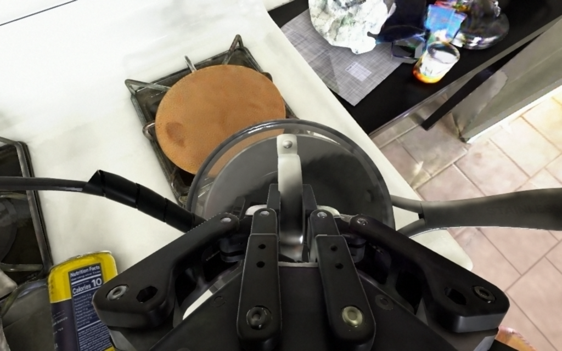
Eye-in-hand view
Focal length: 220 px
Question: Which is the more faraway one, the plastic container located at column 416, row 44 or the grate located at column 39, row 232?
Answer: That would be the plastic container.

Question: For the point at column 4, row 134 and the point at column 195, row 282, how much farther from the camera is the first?
Answer: Close to 26 centimetres.

Question: Estimate the true distance between the grate located at column 39, row 232 and the point at column 4, row 134.
Answer: approx 19 centimetres

Question: Estimate how far from the lens the point at column 24, row 350 is.
Answer: The camera is 27 centimetres from the point at column 24, row 350.

Question: Is the point at column 8, row 93 farther from the camera than the pot located at column 492, row 211, or is it the other way around?
Answer: The point at column 8, row 93 is more distant.

Question: How far is the point at column 231, row 39 from me, looking through this camera?
Answer: 42 centimetres.

Question: What's the depth of the point at column 374, row 305 in this frame?
Answer: Estimated at 7 centimetres.

